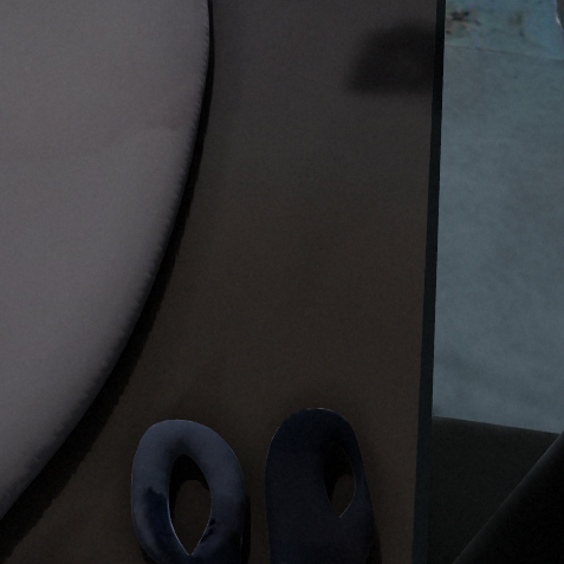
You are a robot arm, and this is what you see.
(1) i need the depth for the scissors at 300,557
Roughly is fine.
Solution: 0.27 meters
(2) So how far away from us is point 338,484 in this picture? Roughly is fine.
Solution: 0.30 meters
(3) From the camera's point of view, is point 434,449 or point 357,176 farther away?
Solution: point 434,449
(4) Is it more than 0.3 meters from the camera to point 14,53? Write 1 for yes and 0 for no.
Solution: 1
